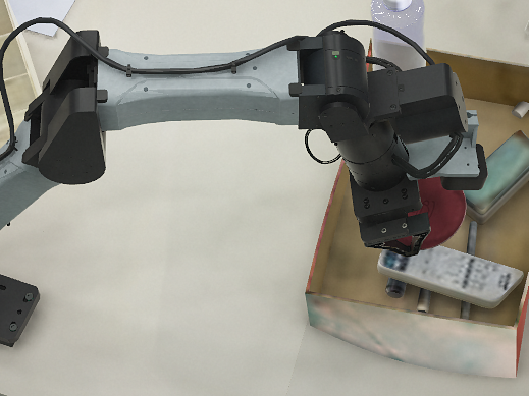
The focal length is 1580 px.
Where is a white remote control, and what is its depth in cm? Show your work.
Location: (446, 266)
Edges: (381, 252), (511, 291)
Apparent span = sqrt((511 - 381)^2 + (291 - 252)^2) = 136 px
Physical span ≈ 14.2 cm
Depth = focal length * physical span / apparent span = 1580 * 14.2 / 136 = 165.0 cm
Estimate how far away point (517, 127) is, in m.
1.806
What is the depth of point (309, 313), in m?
1.683
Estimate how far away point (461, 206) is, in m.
1.607
